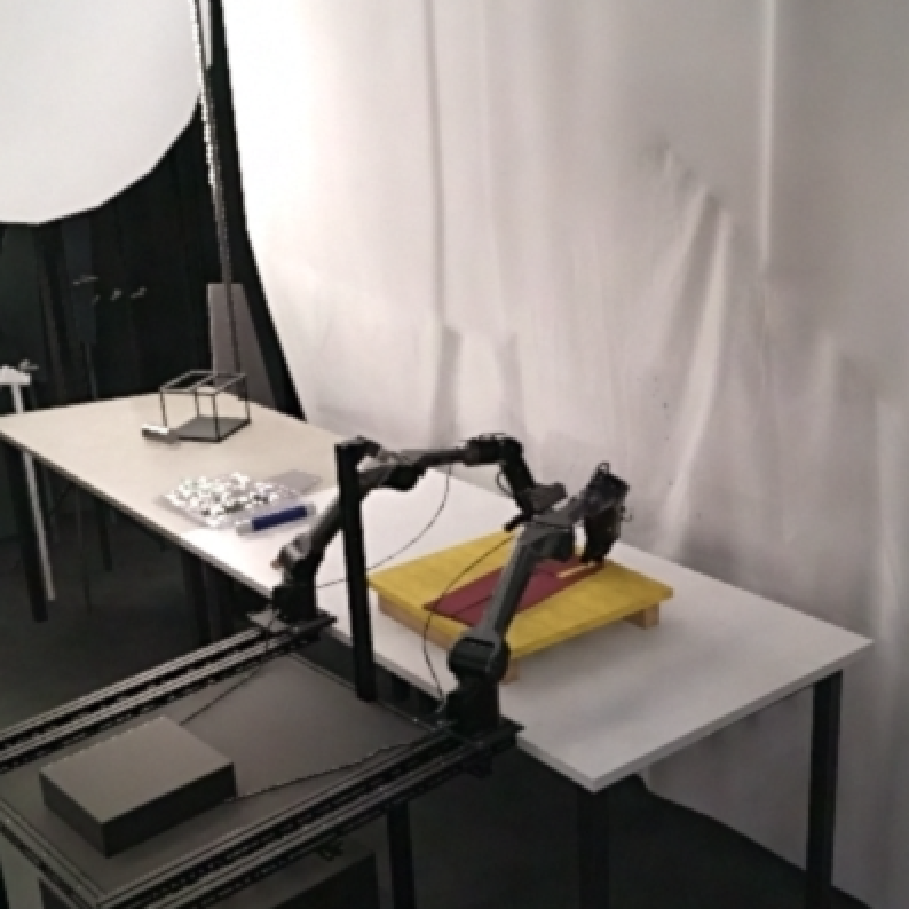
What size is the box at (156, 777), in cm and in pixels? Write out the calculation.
Actual size ≈ 29.0 cm
Opposite edges: (60, 819), (219, 751)
Apparent size = √((219 − 60)² + (819 − 751)²) = 173 px
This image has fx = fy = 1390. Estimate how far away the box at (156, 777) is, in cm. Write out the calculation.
Depth = focal length × actual size ÷ apparent size = 1390 × 29.0 ÷ 173 = 233.0 cm
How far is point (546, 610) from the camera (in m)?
2.773
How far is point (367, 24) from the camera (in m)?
3.722
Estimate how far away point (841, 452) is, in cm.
279.3
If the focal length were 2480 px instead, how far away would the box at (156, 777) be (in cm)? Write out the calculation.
Depth = focal length × actual size ÷ apparent size = 2480 × 29.0 ÷ 173 = 415.7 cm
